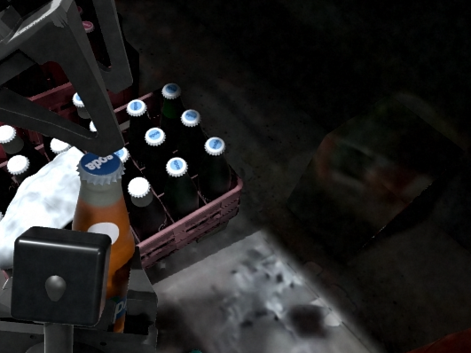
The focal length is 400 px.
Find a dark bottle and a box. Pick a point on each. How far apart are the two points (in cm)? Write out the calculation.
Dark bottle: pixel (208, 171), depth ≈ 60.1 cm
Box: pixel (359, 179), depth ≈ 65.3 cm
Offset across the image ≈ 25.1 cm
Depth offset = 65.3 − 60.1 = 5.2 cm
Distance = √(offset across the image² + depth offset²) = √(25.1² + 5.2²) = 25.6 cm
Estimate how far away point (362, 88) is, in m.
0.860
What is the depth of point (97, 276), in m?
0.185
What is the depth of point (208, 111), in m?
0.974
